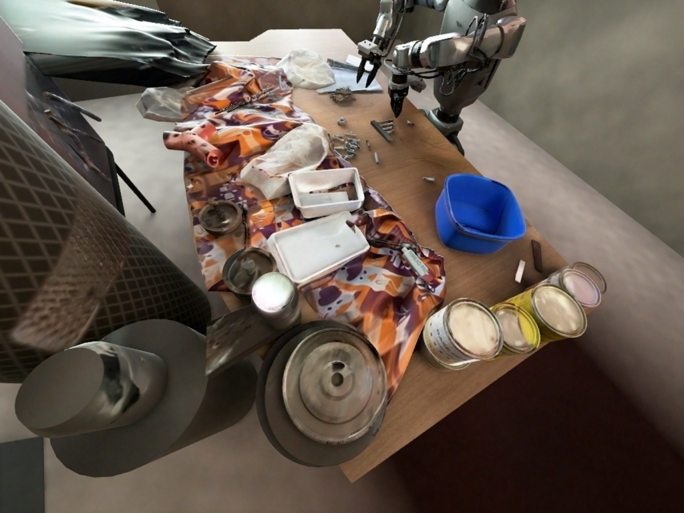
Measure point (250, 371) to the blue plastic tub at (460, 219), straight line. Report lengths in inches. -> 38.1 inches.
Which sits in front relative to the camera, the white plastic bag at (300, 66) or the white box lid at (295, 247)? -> The white box lid.
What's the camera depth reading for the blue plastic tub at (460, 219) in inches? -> 28.0 inches.
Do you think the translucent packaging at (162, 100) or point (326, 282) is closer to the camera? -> Point (326, 282).
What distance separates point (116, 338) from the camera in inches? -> 22.3 inches.
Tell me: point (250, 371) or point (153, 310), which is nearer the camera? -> Point (153, 310).
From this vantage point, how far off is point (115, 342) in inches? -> 22.1 inches.
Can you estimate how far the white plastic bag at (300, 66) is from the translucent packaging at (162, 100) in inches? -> 20.7 inches.
